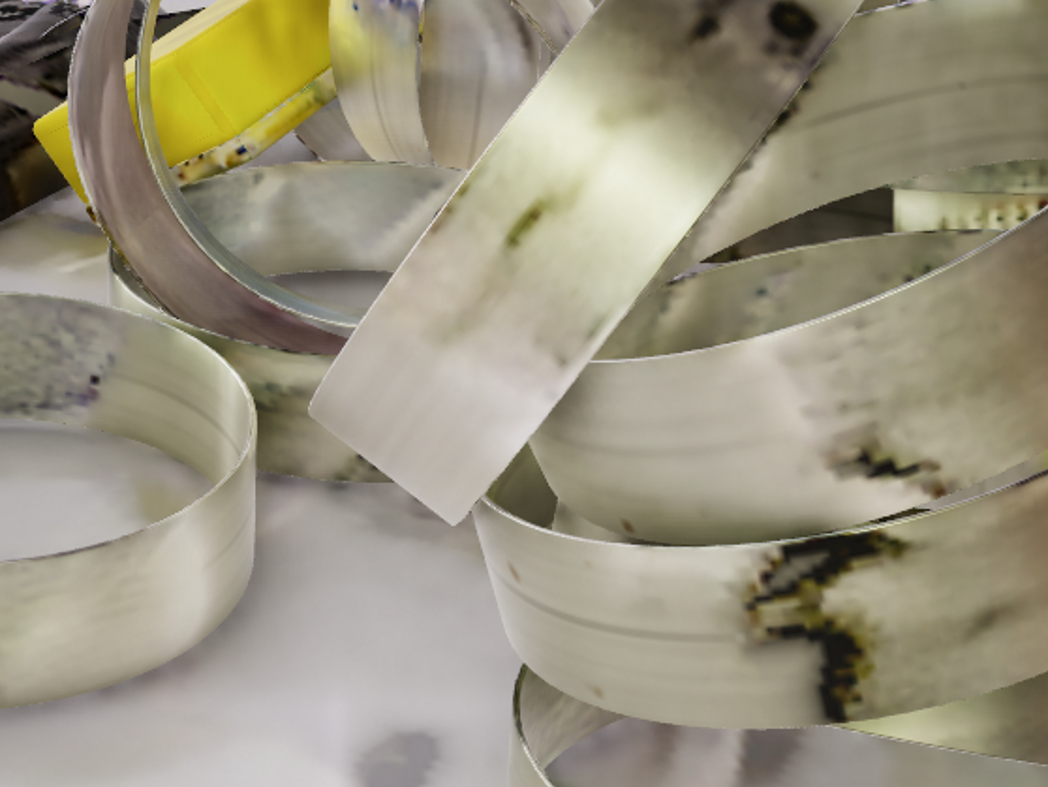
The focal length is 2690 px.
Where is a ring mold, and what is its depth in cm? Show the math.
Position in the image: (417, 376)
Opposite edges: (514, 111), (683, 241)
Span in pixels = √((683 - 514)² + (241 - 111)²) = 213 px
Actual span ≈ 3.1 cm
Distance = focal length × actual span / span in pixels = 2690 × 3.1 / 213 = 39.2 cm
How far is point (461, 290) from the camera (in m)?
0.402
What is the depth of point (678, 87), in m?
0.398
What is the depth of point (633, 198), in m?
0.396
